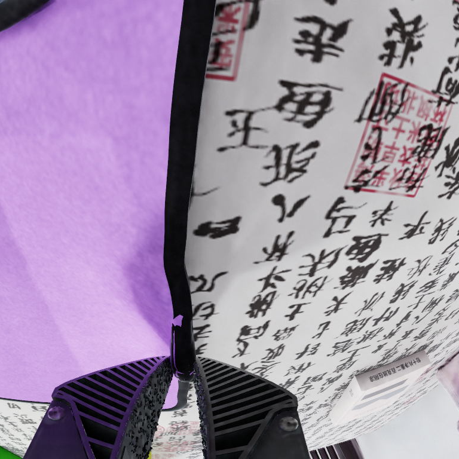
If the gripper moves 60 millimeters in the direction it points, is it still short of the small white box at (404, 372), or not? yes
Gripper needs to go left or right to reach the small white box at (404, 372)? right
